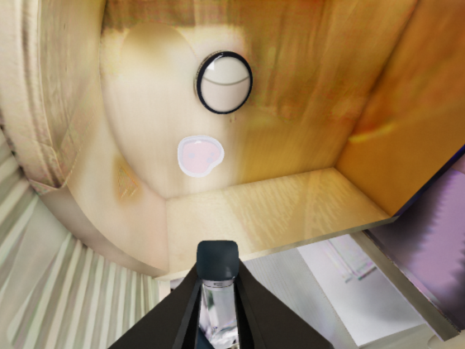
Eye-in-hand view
Prompt: How big a vertical shift, in the tool frame, aims the gripper at the pink heart-shaped container seen at (203, 157)? Answer in millimeters. Don't use digits.
Response: Fifty-two millimetres up

Prompt: Aligning with the round black-rimmed disc seen at (215, 88). Lateral correction? Vertical correction? Answer in millimeters. Don't use digits.
Response: Two millimetres left, then one hundred twenty millimetres up

Prompt: Along the gripper's pointing direction, would the pink heart-shaped container seen at (203, 157) lie beyond a 200 millimetres advance?
Response: No

